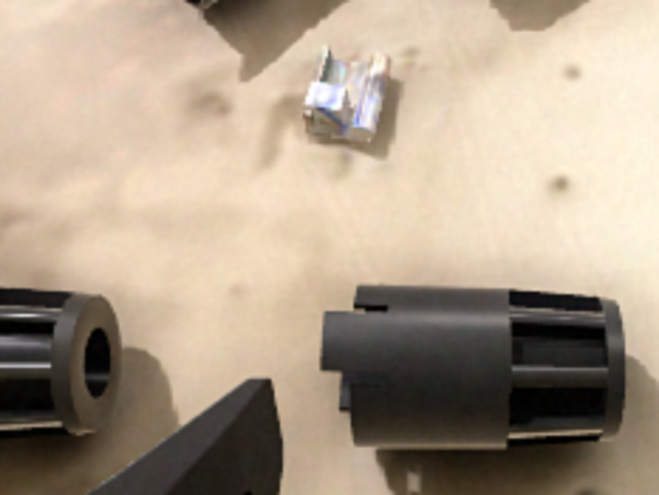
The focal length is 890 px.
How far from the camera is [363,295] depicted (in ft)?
0.421

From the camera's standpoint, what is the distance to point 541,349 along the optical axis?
123 millimetres

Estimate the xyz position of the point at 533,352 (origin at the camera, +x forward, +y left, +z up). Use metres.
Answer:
(0.123, -0.029, -0.015)

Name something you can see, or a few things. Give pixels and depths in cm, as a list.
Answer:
- clip (352, 114): 16.5 cm

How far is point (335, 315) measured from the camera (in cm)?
12.6

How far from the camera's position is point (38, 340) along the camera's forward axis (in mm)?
137

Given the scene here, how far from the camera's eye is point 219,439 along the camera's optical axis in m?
0.095

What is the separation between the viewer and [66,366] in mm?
133

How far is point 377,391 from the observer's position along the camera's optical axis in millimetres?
122

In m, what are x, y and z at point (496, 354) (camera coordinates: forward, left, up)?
(0.120, -0.023, -0.015)

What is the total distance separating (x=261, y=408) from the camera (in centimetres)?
11.1

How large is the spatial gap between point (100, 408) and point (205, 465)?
0.058 metres
